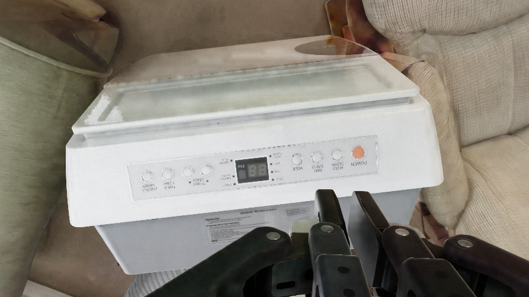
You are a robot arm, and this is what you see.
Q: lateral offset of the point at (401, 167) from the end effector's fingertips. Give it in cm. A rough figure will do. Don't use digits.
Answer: right thirteen centimetres
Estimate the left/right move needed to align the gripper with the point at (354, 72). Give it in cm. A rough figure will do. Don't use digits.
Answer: right eight centimetres
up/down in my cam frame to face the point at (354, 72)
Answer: up
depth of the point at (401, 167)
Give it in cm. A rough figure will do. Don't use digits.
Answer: forty-seven centimetres
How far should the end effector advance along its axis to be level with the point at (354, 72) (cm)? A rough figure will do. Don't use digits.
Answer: forty-two centimetres
